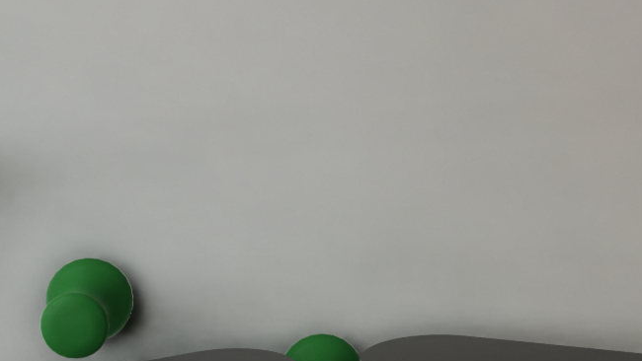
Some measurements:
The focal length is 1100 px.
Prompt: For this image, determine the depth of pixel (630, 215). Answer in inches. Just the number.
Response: 8.1

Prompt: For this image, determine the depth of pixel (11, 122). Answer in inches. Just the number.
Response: 7.7

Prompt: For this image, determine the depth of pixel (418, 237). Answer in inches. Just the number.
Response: 8.0

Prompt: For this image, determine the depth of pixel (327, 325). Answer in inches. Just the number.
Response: 8.0

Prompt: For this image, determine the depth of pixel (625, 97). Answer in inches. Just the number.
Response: 7.9

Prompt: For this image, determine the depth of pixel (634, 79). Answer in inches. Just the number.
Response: 7.9

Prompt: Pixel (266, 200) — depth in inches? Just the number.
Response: 7.9

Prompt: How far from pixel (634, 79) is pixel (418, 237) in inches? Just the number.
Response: 1.9

